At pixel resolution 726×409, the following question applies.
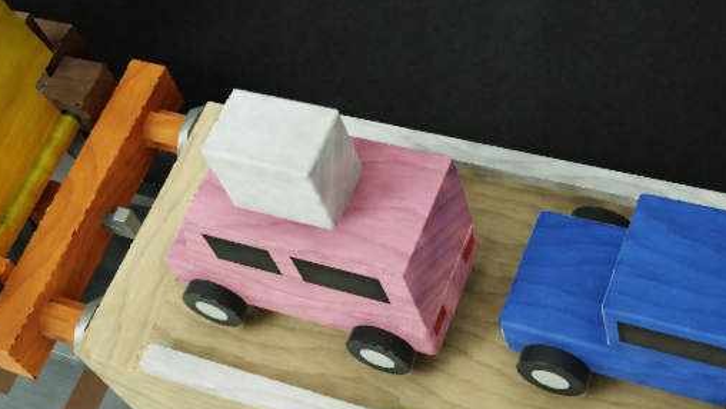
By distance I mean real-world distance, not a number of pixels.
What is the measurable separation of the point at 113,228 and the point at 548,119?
129 millimetres

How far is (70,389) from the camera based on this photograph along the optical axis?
1.135 ft

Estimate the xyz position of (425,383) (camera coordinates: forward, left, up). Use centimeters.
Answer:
(26.7, -1.3, -3.9)

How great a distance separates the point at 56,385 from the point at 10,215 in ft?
0.182

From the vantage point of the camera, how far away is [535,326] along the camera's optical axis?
0.248 meters

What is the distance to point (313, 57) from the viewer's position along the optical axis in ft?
1.297

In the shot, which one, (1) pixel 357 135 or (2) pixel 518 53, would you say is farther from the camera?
(2) pixel 518 53

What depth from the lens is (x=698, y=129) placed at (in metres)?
0.347

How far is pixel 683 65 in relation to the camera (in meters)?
0.360

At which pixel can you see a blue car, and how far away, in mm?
[706,341], 222 mm

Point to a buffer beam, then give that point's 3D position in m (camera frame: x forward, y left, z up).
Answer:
(56, 289), at (0.316, 0.079, -0.022)

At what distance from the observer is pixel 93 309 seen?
0.306 meters

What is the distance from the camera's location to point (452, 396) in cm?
26.4

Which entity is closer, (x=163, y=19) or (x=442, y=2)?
(x=442, y=2)

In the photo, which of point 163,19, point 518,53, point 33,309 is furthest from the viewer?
point 163,19

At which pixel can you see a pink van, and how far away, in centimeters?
[378, 255], 23.8 centimeters

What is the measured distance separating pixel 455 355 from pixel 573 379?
3.1cm

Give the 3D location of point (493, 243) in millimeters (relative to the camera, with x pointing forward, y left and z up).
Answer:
(281, -30, -9)

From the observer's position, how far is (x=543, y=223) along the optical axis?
260 millimetres

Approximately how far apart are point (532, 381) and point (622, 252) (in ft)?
0.129
